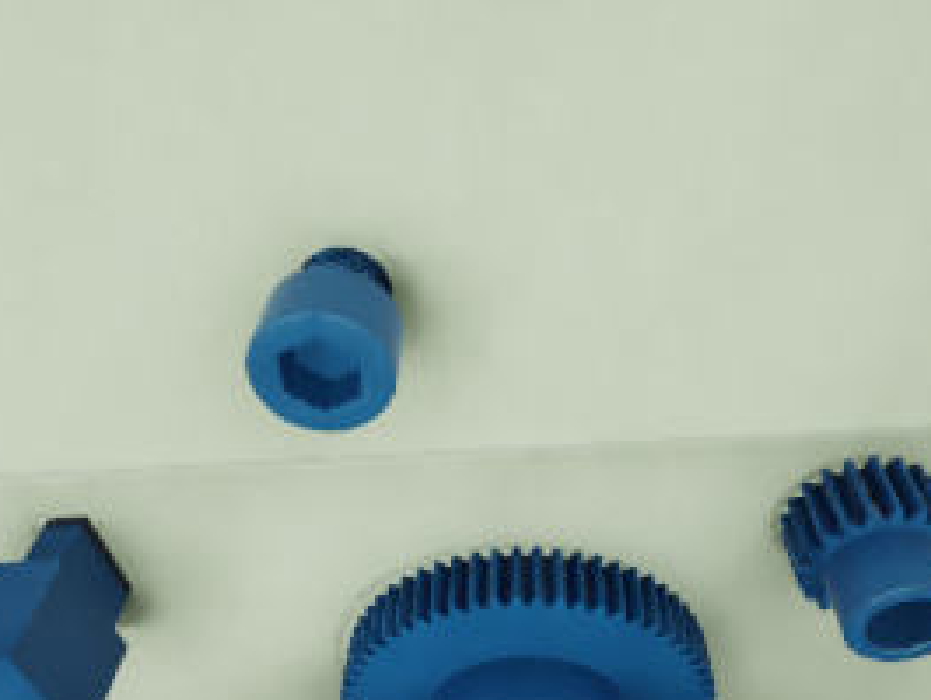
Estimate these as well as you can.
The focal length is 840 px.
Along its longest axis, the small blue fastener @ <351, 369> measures 0.7 inches.
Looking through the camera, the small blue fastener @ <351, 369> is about 3.0 inches away.
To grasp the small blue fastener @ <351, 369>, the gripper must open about 0.5 inches.
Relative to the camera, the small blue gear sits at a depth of 4.2 inches.
